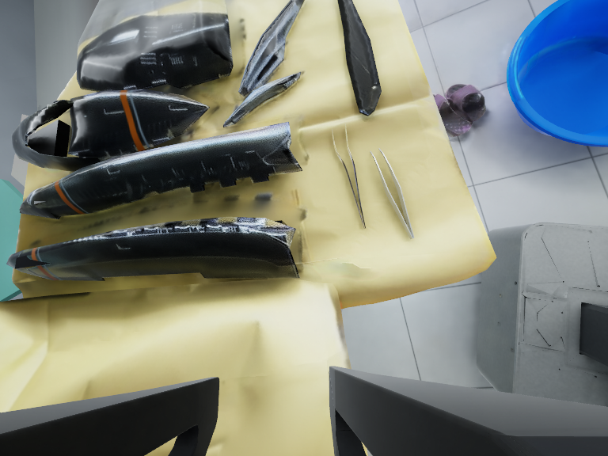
range to the small grey fin @ (x=271, y=86) (metres): 0.248
the long black hull @ (x=123, y=256) L-R distance from jaws (metres): 0.164 left
distance from fingertips to the small black fin @ (x=361, y=44) (metres): 0.322
wrist-cam vertical offset from the gripper axis to the silver tweezers @ (x=407, y=227) (metres): 0.074 up
